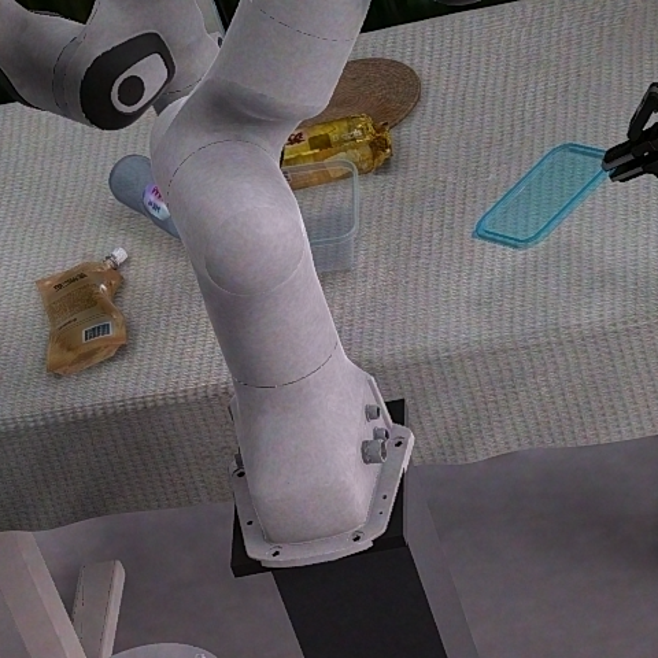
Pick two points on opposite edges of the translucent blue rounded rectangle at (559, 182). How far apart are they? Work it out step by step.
Real size ≈ 14.4 cm
Edge pixels: (497, 243), (595, 148)
Size in pixels = sqrt((595 - 497)^2 + (243 - 148)^2) = 136 px
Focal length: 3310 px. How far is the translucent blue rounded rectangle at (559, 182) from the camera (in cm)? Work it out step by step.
Distance from the camera = focal length * real size / size in pixels = 3310 * 14.4 / 136 = 350.5 cm
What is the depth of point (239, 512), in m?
3.221
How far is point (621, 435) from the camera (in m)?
3.384
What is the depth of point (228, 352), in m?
3.141
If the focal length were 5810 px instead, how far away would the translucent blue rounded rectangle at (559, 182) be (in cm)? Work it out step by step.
Distance from the camera = focal length * real size / size in pixels = 5810 * 14.4 / 136 = 615.2 cm
